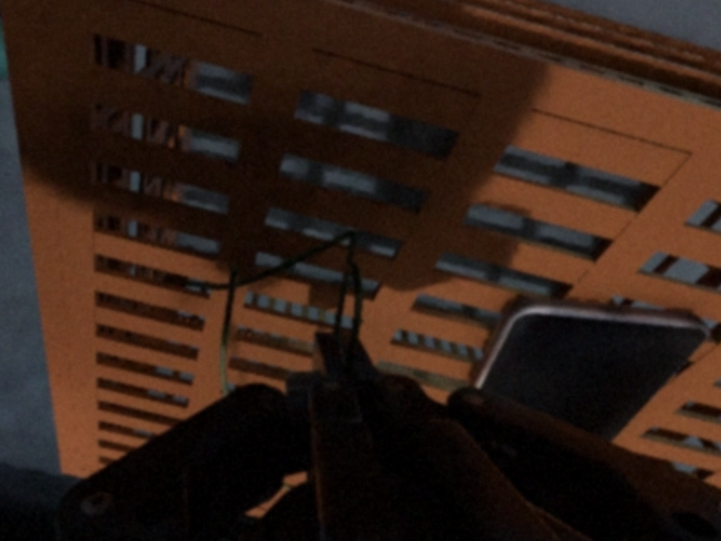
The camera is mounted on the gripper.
Operator: Work out how far the point at (62, 115) is from the camera's viewpoint. Reply in plain English.
Robot: Looking through the camera, the point at (62, 115) is about 14.1cm away.
Operator: Give me the direct distance from the point at (553, 342) to the point at (692, 514). Reply in plain English.
Robot: The distance of the point at (553, 342) from the point at (692, 514) is about 11.8cm.
Operator: Out of the point at (692, 514) and the point at (304, 354), which is closer in? Reply in plain English.
Robot: Depth-wise, of the point at (692, 514) and the point at (304, 354), the nearer is the point at (692, 514).
Operator: Find the real distance, not the image one, between the point at (660, 485) and the point at (28, 66). Reply in plain English.
Robot: The segment joining the point at (660, 485) and the point at (28, 66) has a length of 19.9cm.
Operator: From this vantage point, how far off is the point at (28, 66)? Reply in plain English.
Robot: From the viewpoint of this photo, the point at (28, 66) is 12.9cm away.
Operator: what is distance of the point at (77, 37) to the camera
Reply in plain English.
Robot: Along the camera's viewing axis, the point at (77, 37) is 12.7cm out.
Operator: Given the point at (660, 485) and the point at (553, 342), return the one closer to the camera. Reply in plain English.
Robot: When the point at (660, 485) and the point at (553, 342) are compared by distance to the camera, the closer is the point at (660, 485).
